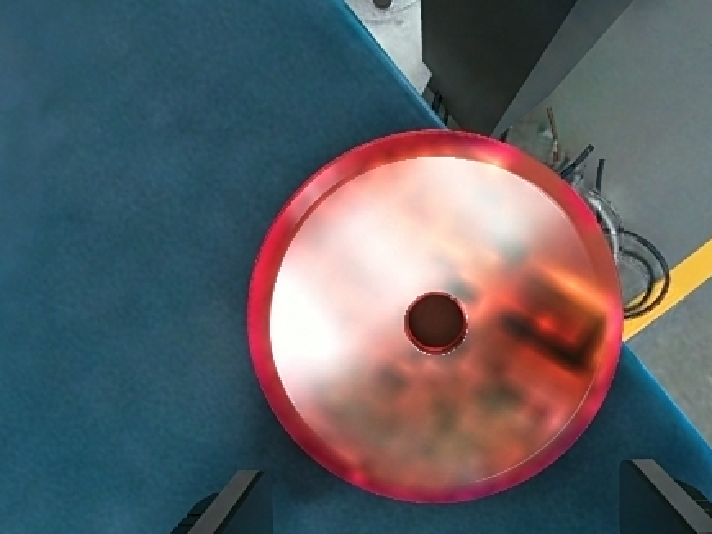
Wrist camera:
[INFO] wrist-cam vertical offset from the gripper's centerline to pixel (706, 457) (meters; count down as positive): -0.004
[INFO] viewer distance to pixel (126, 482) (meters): 0.156
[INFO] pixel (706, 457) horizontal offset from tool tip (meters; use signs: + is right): 0.073
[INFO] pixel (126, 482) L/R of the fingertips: left
